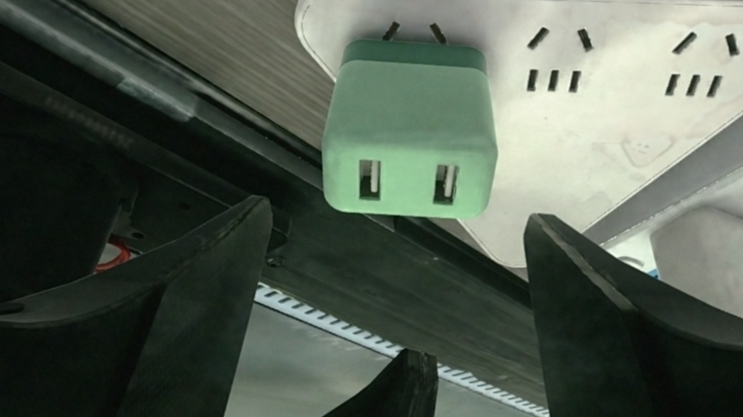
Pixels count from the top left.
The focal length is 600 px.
Am I right that the green plug located at (422, 131) is wider than 0.097 meters?
[A] Yes
[B] No
B
Tell me how far into the scene the green plug located at (422, 131) sits, measured from the camera.
[A] 0.138 meters
[B] 1.010 meters
[C] 0.267 meters
[D] 0.520 meters
A
